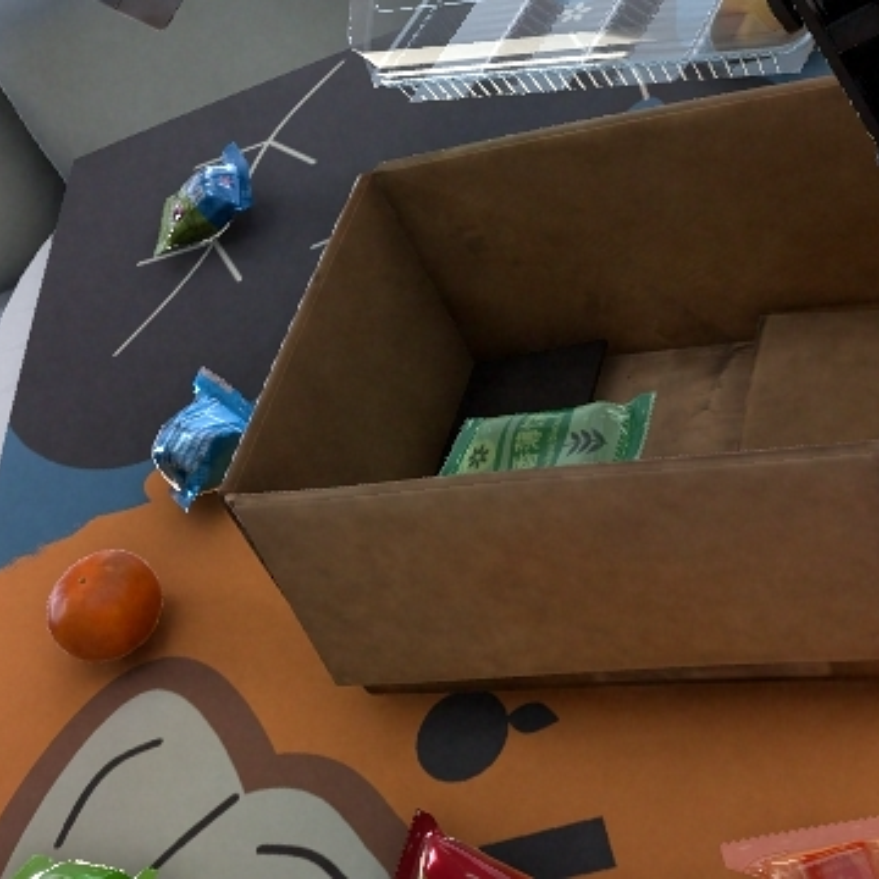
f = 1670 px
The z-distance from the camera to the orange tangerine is 57.4cm.
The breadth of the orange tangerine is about 4.1cm.
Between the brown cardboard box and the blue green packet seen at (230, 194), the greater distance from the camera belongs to the blue green packet.
